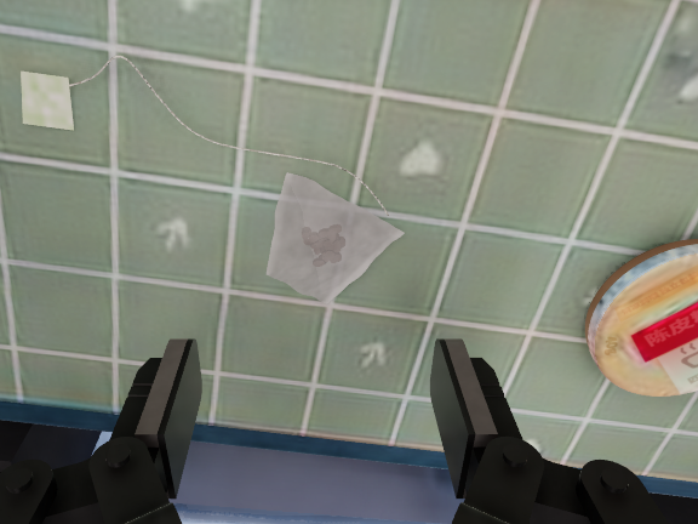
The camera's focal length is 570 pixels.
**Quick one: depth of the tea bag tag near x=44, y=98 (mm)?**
211 millimeters

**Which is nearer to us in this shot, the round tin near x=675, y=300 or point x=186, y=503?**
The round tin near x=675, y=300

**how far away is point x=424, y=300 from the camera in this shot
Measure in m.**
0.268 meters

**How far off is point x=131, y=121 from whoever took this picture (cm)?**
21.9 centimeters

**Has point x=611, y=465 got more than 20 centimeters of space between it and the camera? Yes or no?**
No

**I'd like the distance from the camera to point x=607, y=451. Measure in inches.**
12.8 inches

